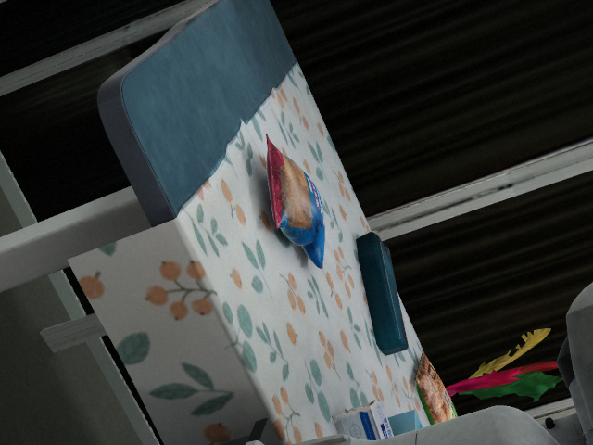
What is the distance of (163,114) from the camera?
3.575 ft

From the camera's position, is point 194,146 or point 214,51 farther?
point 214,51

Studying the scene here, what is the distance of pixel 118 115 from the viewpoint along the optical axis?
100.8cm

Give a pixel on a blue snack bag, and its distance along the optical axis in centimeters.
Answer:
(298, 195), 129.6 centimeters

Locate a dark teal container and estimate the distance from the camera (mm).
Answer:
(380, 298), 1568 mm

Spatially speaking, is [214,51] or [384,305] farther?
[384,305]

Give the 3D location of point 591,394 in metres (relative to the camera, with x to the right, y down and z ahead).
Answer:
(0.233, 0.136, 0.909)

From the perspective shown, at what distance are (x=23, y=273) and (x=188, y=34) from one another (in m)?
0.381

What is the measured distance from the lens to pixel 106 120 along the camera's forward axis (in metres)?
1.011

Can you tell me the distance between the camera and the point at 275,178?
126.8 cm

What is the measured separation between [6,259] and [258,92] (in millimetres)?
370

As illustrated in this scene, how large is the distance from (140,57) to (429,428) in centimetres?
45.1

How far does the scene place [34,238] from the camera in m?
1.396

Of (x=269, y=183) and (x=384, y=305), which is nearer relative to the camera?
(x=269, y=183)

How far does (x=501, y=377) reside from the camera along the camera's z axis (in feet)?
5.718

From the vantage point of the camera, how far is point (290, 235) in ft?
4.221

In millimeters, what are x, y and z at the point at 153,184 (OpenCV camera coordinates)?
(-127, -34, 1021)

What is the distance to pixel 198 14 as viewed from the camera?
1309 mm

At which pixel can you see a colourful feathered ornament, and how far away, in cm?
(498,385), 175.2 cm

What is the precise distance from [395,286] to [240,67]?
0.409 meters
